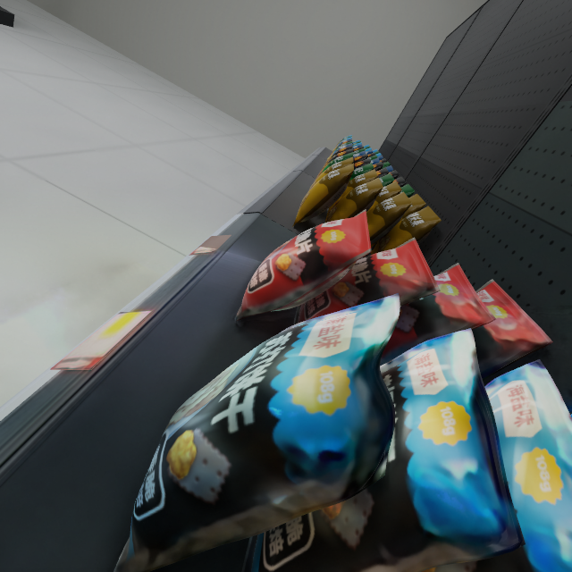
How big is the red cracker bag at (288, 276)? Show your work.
True size ≈ 16.0 cm
Opposite edges: (241, 305), (368, 229)
Size in the image = √((368 − 241)² + (305 − 229)²) = 148 px
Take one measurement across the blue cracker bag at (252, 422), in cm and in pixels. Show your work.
True size ≈ 8.4 cm
Opposite edges: (230, 366), (290, 520)
Size in the image = √((290 − 230)² + (520 − 366)²) = 165 px
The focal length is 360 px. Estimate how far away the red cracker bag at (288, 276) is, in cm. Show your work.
Depth = focal length × true size ÷ size in the image = 360 × 16.0 ÷ 148 = 38.9 cm
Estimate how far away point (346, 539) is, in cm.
17.0
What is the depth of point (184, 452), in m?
0.167
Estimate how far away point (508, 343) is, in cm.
35.1
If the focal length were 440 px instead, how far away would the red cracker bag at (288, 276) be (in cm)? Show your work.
Depth = focal length × true size ÷ size in the image = 440 × 16.0 ÷ 148 = 47.6 cm
